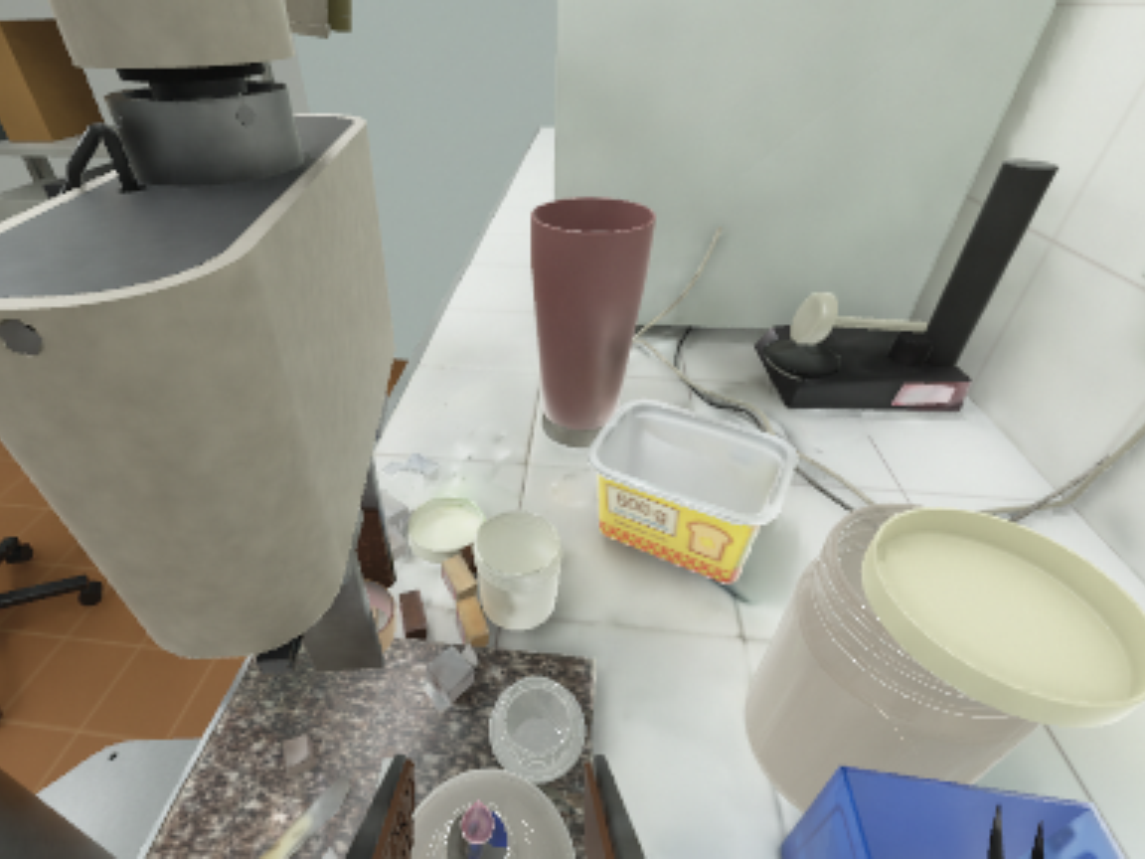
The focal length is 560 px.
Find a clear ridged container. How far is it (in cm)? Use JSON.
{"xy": [556, 738], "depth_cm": 30.0}
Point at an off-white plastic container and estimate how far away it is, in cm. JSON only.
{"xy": [520, 553], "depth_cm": 39.6}
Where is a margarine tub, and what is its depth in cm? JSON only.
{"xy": [702, 520], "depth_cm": 36.3}
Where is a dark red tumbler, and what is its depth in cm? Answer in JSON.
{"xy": [579, 362], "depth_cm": 46.1}
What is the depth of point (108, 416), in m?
0.080
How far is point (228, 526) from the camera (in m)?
0.099
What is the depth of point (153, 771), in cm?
84.6
